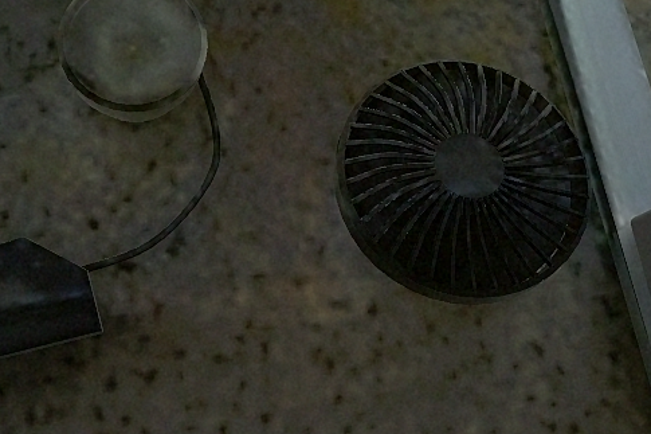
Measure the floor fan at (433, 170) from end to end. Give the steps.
True size: about 20.8 cm
Edges: (341, 134), (583, 231)
Size in pixels = sqrt((583 - 341)^2 + (231 - 134)^2) = 261 px
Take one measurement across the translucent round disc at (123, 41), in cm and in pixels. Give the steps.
True size: about 12.0 cm
Edges: (64, 12), (198, 79)
Size in pixels = sqrt((198 - 64)^2 + (79 - 12)^2) = 150 px
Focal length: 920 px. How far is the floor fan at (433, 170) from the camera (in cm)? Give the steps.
Depth = focal length * true size / size in pixels = 920 * 20.8 / 261 = 73.3 cm
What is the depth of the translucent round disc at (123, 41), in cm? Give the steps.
Depth = focal length * true size / size in pixels = 920 * 12.0 / 150 = 73.6 cm
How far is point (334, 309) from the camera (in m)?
0.774
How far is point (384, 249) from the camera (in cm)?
73.7
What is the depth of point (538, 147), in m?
0.777
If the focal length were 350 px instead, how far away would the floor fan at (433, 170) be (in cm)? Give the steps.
Depth = focal length * true size / size in pixels = 350 * 20.8 / 261 = 27.9 cm
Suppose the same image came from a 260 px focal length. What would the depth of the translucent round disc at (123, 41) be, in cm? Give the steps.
Depth = focal length * true size / size in pixels = 260 * 12.0 / 150 = 20.8 cm
